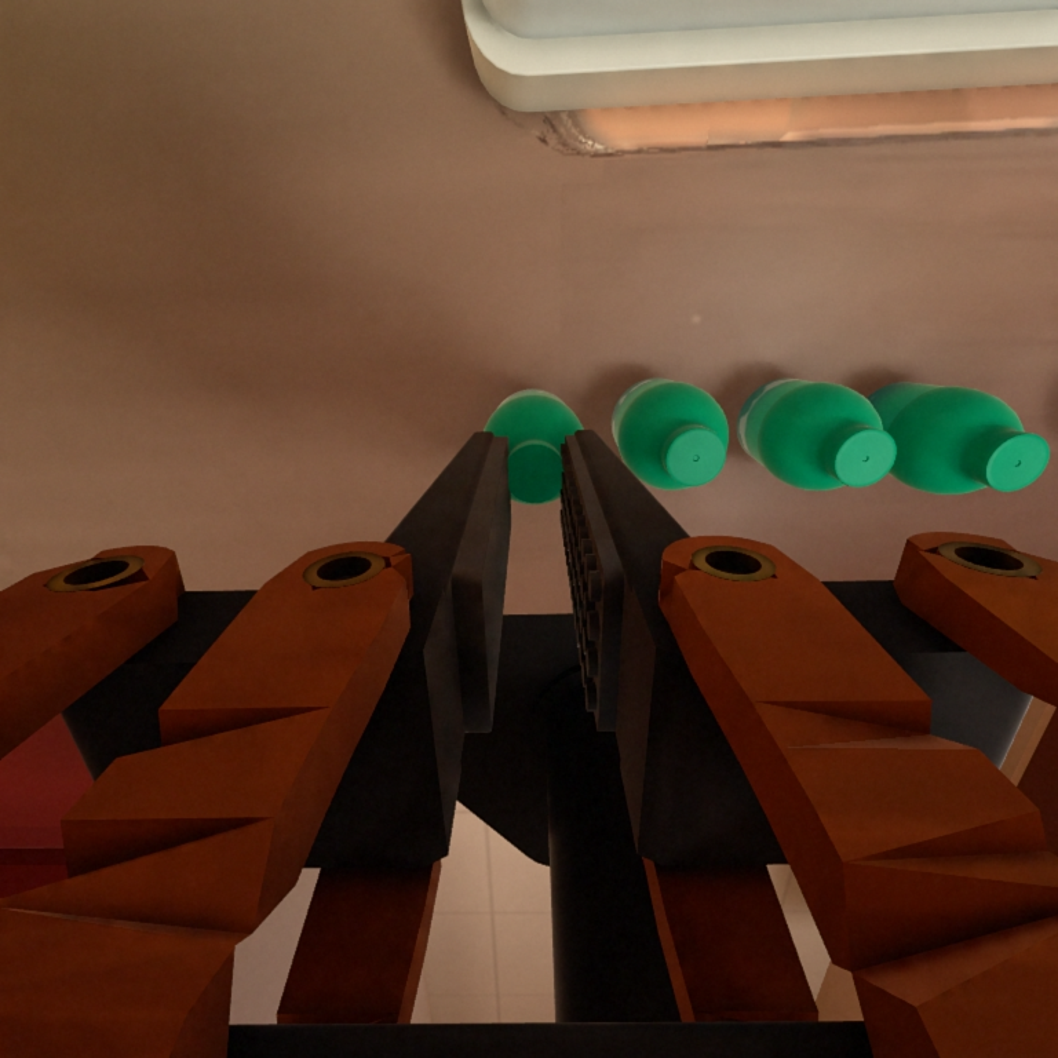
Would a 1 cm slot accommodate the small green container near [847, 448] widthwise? No
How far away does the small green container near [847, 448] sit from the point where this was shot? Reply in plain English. 10.5 cm or so.
